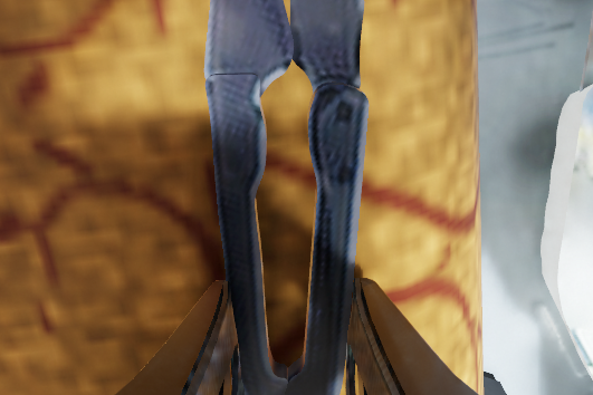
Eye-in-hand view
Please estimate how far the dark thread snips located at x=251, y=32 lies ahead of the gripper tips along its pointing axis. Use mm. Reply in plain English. Depth-wise, along the approach, the dark thread snips located at x=251, y=32 lies in front of the fingers by 9 mm.
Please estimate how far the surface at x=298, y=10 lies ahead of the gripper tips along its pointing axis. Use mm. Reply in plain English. Depth-wise, along the approach, the surface at x=298, y=10 lies in front of the fingers by 11 mm.
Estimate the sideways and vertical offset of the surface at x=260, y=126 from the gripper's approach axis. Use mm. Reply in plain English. The alignment correction needed for the surface at x=260, y=126 in the gripper's frame is 5 mm to the left and 37 mm up.
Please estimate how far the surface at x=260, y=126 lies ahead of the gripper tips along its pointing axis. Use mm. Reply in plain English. Depth-wise, along the approach, the surface at x=260, y=126 lies in front of the fingers by 5 mm.
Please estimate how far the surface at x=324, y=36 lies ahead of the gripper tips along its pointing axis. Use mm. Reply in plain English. Depth-wise, along the approach, the surface at x=324, y=36 lies in front of the fingers by 10 mm.
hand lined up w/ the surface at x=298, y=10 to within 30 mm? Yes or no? no
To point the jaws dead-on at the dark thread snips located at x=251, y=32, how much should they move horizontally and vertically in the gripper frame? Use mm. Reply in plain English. The sideways and vertical offset from the gripper's axis to the dark thread snips located at x=251, y=32 is 6 mm to the left and 53 mm up.
